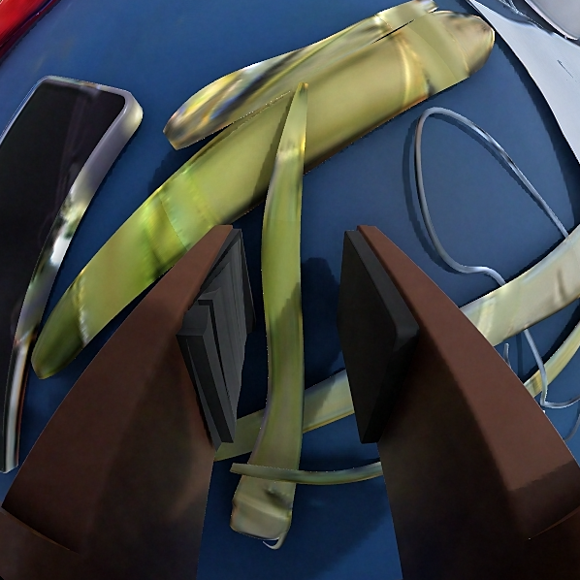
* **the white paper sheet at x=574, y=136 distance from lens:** 7 centimeters.
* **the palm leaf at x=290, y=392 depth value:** 6 centimeters.
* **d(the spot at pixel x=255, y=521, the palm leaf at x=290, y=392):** 5 centimeters.
